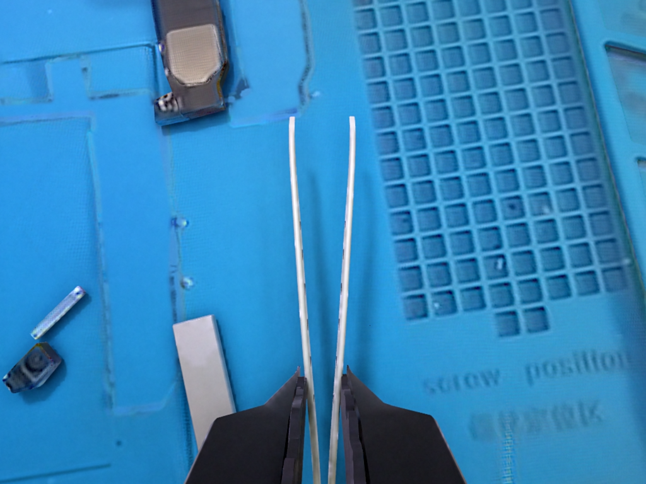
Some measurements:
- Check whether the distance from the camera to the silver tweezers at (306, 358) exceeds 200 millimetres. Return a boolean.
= False
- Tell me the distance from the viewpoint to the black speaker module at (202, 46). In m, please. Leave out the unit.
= 0.125
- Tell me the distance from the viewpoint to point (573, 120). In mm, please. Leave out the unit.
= 128
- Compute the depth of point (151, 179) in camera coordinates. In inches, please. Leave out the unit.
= 4.9
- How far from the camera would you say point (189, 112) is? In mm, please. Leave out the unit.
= 122
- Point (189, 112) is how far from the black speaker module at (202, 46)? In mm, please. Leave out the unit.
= 20
